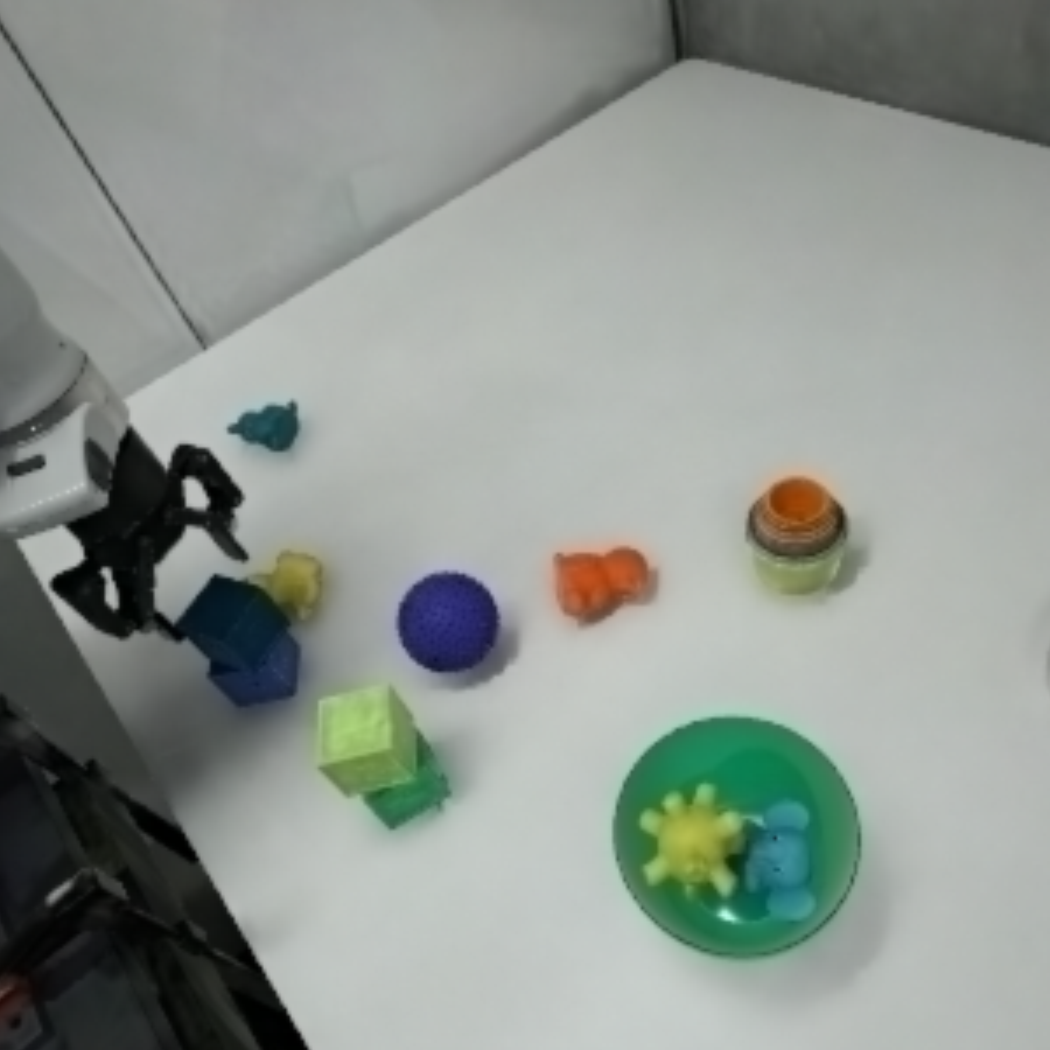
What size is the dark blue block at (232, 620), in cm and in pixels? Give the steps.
Actual size ≈ 7.5 cm
Edge pixels: (199, 594), (272, 652)
Size in the image = √((272 - 199)² + (652 - 594)²) = 93 px
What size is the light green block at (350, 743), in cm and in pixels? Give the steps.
Actual size ≈ 7.5 cm
Edge pixels: (315, 752), (416, 728)
Size in the image = √((416 - 315)² + (752 - 728)²) = 104 px
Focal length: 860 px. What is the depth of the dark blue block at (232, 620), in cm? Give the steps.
Depth = focal length × actual size / size in the image = 860 × 7.5 / 93 = 69.4 cm
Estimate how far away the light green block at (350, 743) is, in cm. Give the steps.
Depth = focal length × actual size / size in the image = 860 × 7.5 / 104 = 62.0 cm
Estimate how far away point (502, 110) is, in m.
1.24
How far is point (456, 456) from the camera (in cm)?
91.3
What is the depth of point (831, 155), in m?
1.14
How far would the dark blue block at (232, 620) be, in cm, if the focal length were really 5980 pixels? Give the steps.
Depth = focal length × actual size / size in the image = 5980 × 7.5 / 93 = 482.3 cm
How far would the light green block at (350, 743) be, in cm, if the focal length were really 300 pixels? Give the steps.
Depth = focal length × actual size / size in the image = 300 × 7.5 / 104 = 21.6 cm
